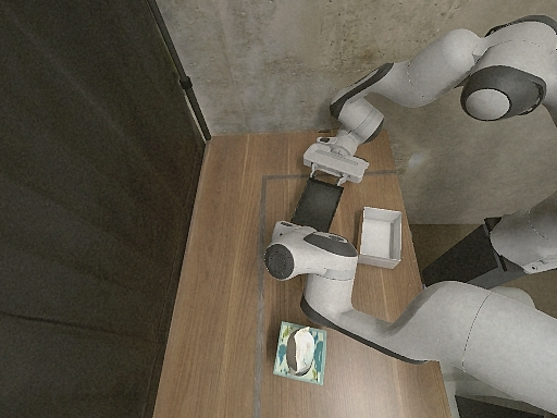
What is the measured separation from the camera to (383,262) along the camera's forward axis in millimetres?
803

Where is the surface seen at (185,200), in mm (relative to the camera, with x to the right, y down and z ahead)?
(-322, -28, 953)

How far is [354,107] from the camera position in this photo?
823 millimetres

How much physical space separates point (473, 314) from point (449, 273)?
2.866 ft

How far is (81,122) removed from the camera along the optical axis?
1.615 feet

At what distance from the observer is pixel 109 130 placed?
564mm

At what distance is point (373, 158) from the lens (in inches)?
40.72

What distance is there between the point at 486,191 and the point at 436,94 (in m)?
1.165

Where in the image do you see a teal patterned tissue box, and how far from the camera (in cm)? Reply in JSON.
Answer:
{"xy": [319, 361], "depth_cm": 61.9}

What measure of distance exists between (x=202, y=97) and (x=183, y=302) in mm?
715

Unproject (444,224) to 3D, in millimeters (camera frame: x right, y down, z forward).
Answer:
(1092, 104, 1809)

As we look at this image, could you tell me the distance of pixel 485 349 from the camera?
31.4cm

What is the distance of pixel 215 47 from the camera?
0.849 meters

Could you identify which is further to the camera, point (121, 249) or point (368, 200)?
point (368, 200)

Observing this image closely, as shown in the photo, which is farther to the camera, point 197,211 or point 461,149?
point 461,149

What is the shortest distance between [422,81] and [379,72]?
0.413ft

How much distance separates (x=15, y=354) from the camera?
368 mm

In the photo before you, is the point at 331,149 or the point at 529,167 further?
the point at 529,167

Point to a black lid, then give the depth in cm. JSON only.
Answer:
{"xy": [324, 197], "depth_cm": 84.9}
